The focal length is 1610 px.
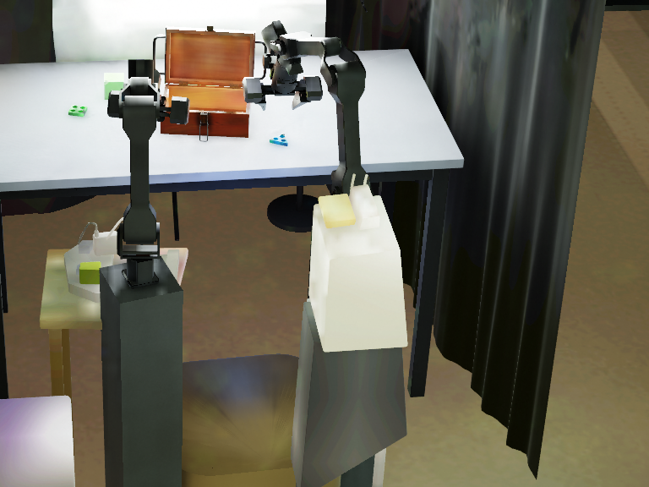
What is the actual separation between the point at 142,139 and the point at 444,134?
99.2 centimetres

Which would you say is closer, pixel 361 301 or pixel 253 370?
pixel 361 301

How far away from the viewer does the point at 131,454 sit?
3584 mm

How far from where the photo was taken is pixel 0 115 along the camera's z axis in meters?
3.982

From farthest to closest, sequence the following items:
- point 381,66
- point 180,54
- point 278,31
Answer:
point 381,66 → point 180,54 → point 278,31

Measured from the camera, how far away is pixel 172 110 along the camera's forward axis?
12.097ft

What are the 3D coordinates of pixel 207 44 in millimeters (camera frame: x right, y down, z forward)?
(-293, -498, 4017)

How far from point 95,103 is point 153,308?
2.808 feet

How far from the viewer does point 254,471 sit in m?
3.716

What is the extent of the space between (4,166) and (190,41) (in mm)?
579

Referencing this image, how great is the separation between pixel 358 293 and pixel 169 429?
0.643 meters

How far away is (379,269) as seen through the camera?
319.0 centimetres

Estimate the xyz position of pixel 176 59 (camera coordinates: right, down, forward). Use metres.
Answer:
(-0.372, -0.461, 4.029)

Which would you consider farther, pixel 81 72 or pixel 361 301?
pixel 81 72

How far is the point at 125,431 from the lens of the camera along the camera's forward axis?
139.39 inches

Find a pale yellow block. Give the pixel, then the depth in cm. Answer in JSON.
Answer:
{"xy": [337, 216], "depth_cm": 325.1}

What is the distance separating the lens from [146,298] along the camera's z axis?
3369mm

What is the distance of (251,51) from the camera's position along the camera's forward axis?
3.999 metres
